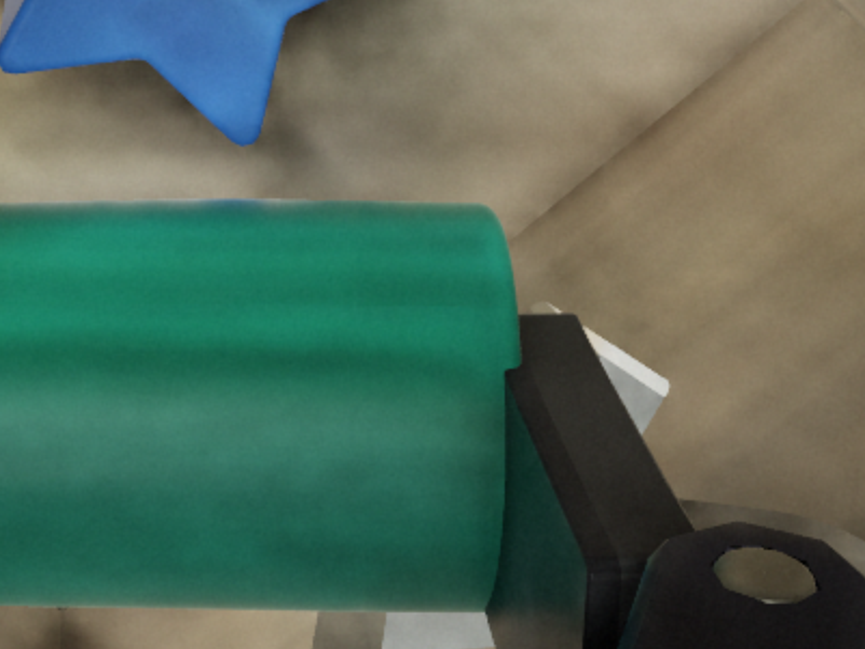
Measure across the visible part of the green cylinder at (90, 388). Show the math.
Actual size ~ 3.0 cm
Edges: (89, 607), (91, 200)
Size in pixels = sqrt((91 - 89)**2 + (607 - 200)**2) = 407 px
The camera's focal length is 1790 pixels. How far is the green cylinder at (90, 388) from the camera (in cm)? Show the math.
Distance from the camera = focal length * actual size / size in pixels = 1790 * 3.0 / 407 = 13.2 cm
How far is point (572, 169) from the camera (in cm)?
20.4
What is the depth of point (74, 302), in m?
0.13
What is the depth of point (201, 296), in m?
0.13
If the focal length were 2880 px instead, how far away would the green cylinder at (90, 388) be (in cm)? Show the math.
Distance from the camera = focal length * actual size / size in pixels = 2880 * 3.0 / 407 = 21.2 cm
